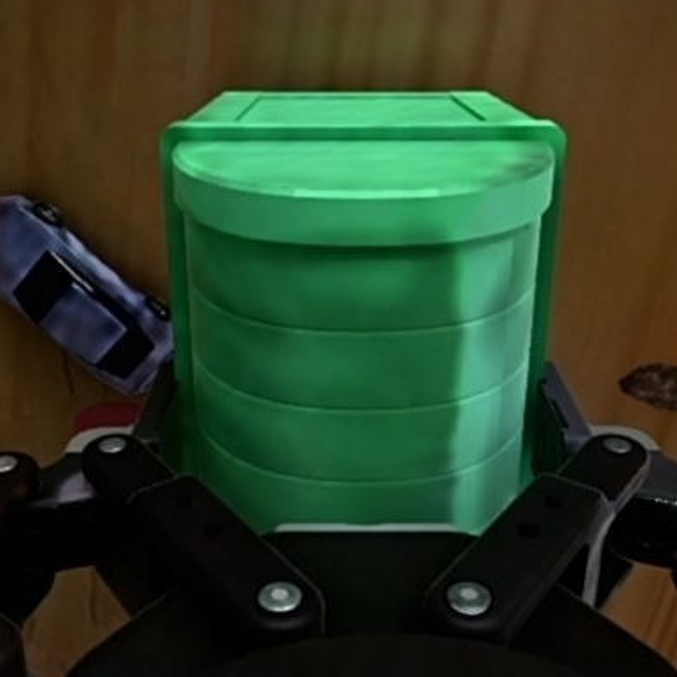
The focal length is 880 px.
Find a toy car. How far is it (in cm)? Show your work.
Location: (131, 353)
Edge pixels: (41, 331), (100, 261)
Apparent span = √((100 − 41)² + (331 − 261)²) = 92 px
Real span ≈ 3.0 cm
Depth = focal length × real span ÷ apparent span = 880 × 3.0 ÷ 92 = 28.7 cm
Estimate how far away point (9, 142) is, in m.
0.284
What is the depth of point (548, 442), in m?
0.182
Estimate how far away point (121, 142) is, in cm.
28.3
